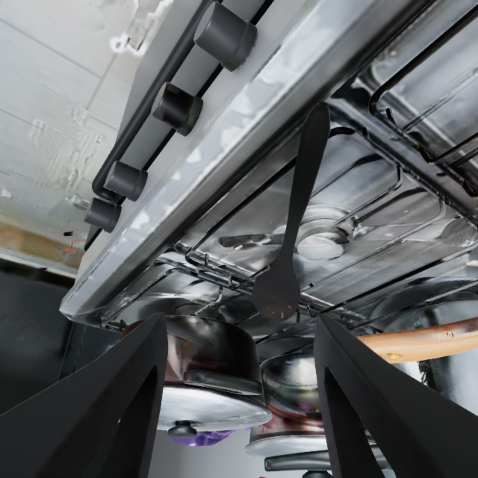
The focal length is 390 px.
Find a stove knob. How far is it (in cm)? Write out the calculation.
Location: (212, 36)
Edge pixels: (200, 21), (248, 52)
Size in pixels = √((248 − 200)² + (52 − 21)²) = 57 px
True size ≈ 4.7 cm
Distance from the camera = focal length × true size ÷ size in pixels = 390 × 4.7 ÷ 57 = 32.2 cm
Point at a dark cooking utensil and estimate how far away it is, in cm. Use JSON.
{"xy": [275, 297], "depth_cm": 44.7}
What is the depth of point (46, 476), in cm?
4.9
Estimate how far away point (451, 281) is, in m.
0.486
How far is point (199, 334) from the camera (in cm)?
46.9
